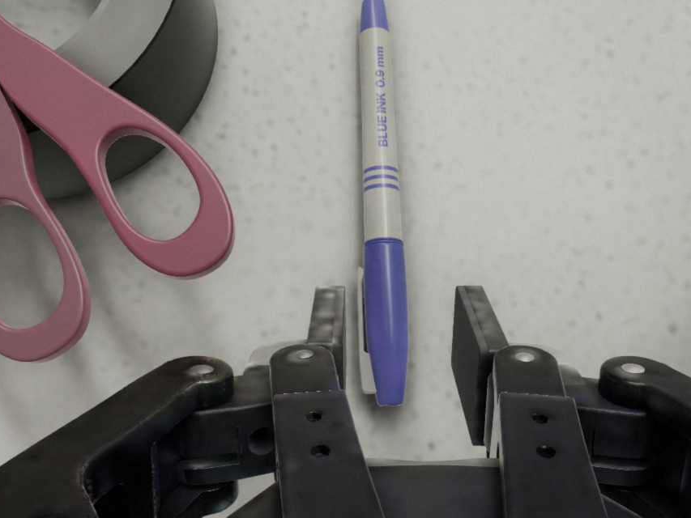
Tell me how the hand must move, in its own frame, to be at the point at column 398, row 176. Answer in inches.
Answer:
right 0.1, then up 1.0, then forward 2.7
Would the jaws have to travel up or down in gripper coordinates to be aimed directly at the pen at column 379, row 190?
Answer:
up
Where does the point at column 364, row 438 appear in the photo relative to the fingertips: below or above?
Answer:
Below.
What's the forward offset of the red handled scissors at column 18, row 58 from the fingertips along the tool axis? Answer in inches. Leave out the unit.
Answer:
1.1
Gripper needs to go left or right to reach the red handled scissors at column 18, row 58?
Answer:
left
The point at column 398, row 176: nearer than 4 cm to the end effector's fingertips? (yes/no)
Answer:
No.
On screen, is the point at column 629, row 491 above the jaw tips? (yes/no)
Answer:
No.
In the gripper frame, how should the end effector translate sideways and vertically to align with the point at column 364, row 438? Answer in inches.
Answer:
left 0.3, then down 1.9
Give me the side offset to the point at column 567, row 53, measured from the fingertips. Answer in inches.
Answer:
right 2.4
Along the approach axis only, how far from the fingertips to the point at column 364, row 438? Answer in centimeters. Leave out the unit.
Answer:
2.4
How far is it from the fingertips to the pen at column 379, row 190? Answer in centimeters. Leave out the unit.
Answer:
5.7
